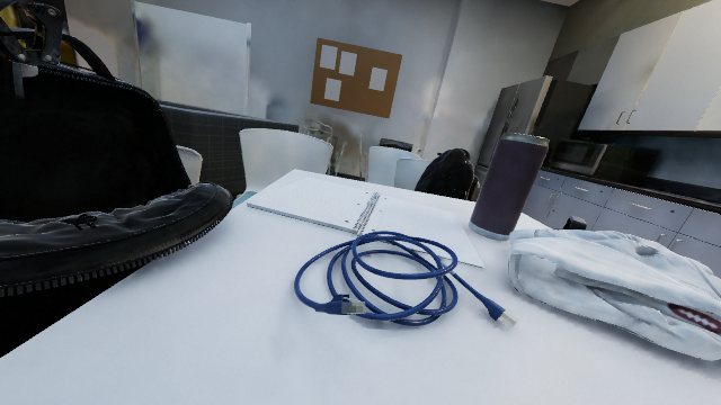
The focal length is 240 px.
How far does the dark bottle near (495,221) extend at its longest? [cm] Number only.
20.8
What depth does the camera see the folded cloth at? [cm] Number only.
24.9
How far is the white notebook near (308,207) away from the folded cloth near (686,315)? [cm] Number only.
49.9
Need depth of the dark bottle near (495,221) from the camera. [cm] Number only.
47.2
